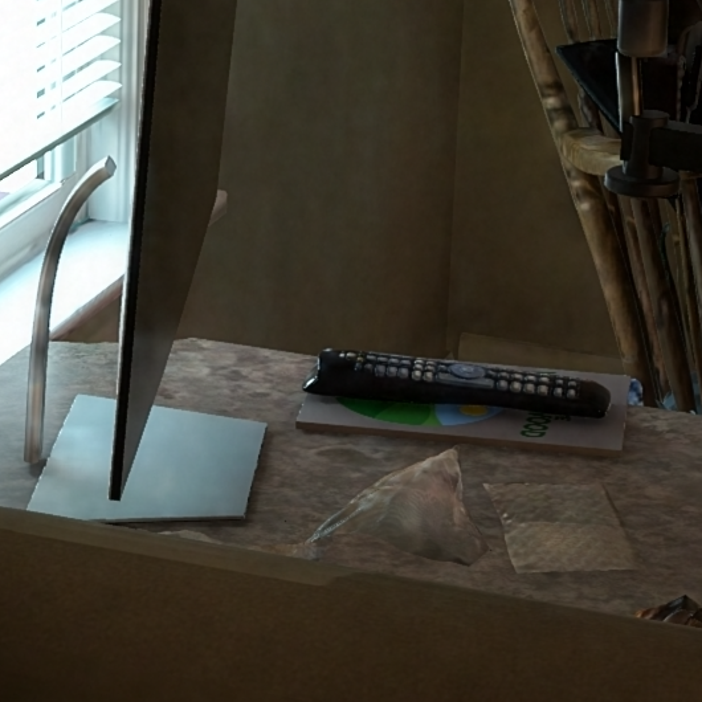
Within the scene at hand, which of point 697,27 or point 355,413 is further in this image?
point 355,413

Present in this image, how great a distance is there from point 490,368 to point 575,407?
0.234ft

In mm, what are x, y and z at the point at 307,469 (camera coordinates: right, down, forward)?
(-29, 81, 2097)

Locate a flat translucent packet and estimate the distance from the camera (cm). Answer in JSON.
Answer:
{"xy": [582, 527], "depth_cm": 199.1}

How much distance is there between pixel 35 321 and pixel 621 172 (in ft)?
2.011

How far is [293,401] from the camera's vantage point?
2.217 m

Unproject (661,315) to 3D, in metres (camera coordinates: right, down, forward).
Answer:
(0.259, -0.029, 2.574)

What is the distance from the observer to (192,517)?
6.558ft

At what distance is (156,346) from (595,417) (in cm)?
42.0

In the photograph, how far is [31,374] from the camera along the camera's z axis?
2.055 metres

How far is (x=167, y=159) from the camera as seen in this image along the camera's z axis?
1805 millimetres

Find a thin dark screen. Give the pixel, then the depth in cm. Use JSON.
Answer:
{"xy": [98, 456], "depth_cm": 209.1}

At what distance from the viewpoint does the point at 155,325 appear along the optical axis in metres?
1.858

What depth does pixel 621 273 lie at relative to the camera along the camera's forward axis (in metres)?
2.623

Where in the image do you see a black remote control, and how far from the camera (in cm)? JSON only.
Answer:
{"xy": [368, 378], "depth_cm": 219.3}

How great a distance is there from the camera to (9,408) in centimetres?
218.3

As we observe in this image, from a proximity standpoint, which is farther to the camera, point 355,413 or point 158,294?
point 355,413

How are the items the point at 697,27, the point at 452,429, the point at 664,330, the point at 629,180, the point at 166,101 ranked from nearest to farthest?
the point at 629,180 < the point at 166,101 < the point at 697,27 < the point at 452,429 < the point at 664,330

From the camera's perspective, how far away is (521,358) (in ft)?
12.348

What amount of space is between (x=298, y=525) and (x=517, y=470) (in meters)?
0.183
